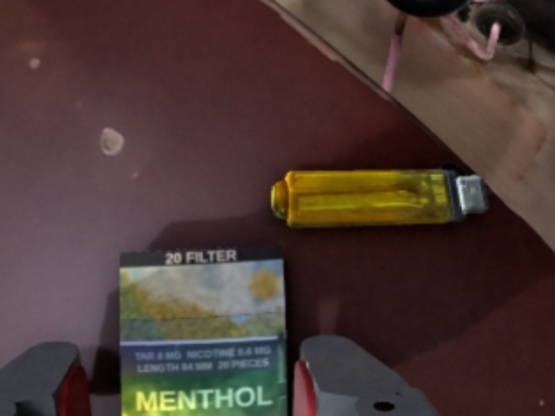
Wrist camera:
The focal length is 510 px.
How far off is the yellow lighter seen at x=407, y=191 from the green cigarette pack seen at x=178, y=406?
12.9 cm
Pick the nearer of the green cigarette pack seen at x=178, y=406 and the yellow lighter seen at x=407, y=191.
the green cigarette pack
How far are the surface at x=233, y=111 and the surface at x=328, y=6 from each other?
105.9 cm
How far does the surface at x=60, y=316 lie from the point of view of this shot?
19.9 cm
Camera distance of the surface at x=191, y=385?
17.7 cm
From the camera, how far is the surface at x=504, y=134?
114.5 cm
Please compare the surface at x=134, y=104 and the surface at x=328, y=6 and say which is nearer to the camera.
the surface at x=134, y=104
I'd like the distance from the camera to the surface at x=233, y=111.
23.3 cm
